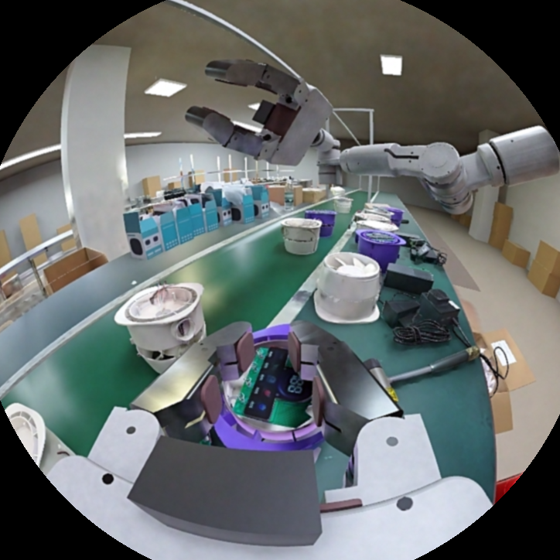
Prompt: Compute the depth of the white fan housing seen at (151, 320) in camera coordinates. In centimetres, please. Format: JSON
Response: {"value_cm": 24.7}

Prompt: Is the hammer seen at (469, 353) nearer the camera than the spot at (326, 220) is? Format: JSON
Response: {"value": true}

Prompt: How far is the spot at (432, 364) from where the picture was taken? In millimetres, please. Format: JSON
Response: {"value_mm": 250}

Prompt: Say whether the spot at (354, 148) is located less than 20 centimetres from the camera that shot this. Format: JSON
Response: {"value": false}

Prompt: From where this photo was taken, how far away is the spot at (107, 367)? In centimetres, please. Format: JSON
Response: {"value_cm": 28.2}

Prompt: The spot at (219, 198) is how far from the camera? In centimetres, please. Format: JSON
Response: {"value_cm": 103.8}

